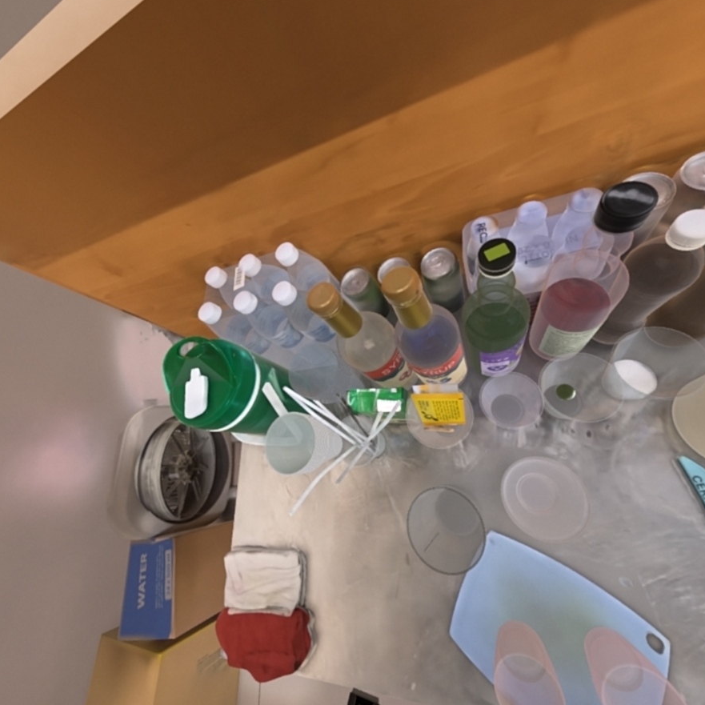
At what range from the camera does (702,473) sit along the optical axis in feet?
1.13

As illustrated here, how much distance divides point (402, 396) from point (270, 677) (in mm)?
459

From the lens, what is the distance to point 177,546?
1.03 m

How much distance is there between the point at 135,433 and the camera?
1.13 m

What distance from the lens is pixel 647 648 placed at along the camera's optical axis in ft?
1.06

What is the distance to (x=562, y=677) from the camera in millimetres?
343

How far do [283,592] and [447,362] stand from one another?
0.44 m

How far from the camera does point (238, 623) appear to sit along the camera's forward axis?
49.2cm

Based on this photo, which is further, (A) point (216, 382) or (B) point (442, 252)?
(B) point (442, 252)

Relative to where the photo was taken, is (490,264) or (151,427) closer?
(490,264)

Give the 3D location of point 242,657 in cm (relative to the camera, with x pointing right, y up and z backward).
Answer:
(-16.9, -46.8, -47.9)

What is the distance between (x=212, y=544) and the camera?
3.784 ft

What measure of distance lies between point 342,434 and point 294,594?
258mm

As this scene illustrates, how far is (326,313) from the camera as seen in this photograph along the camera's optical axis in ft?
0.94

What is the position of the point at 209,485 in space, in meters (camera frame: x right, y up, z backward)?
(-0.645, -0.597, -1.391)

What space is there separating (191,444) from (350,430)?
1100 mm

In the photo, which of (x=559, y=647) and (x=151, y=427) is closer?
(x=559, y=647)
